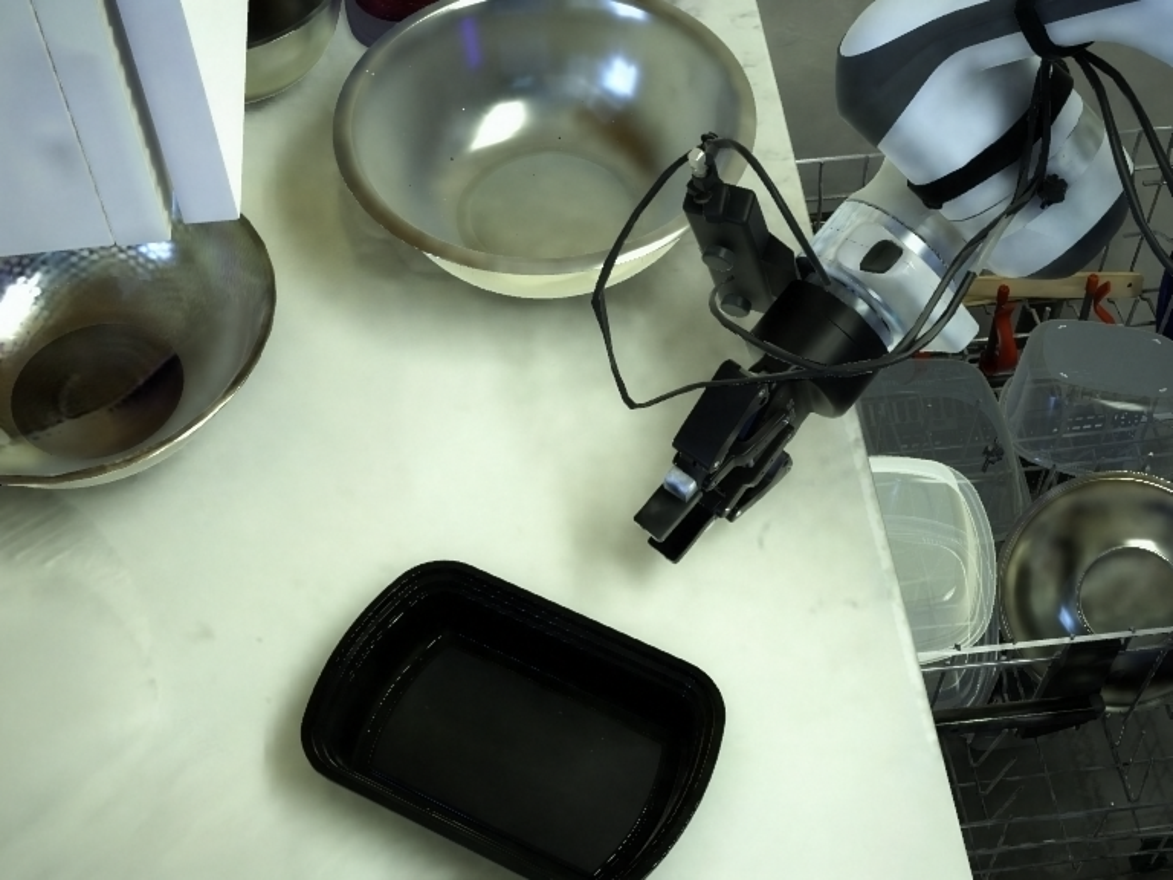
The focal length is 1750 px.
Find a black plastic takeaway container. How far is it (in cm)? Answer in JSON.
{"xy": [630, 723], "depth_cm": 101.5}
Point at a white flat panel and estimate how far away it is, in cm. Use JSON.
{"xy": [171, 54], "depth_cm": 55.3}
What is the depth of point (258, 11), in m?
1.385
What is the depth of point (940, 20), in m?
0.883
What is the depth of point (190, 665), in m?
1.045
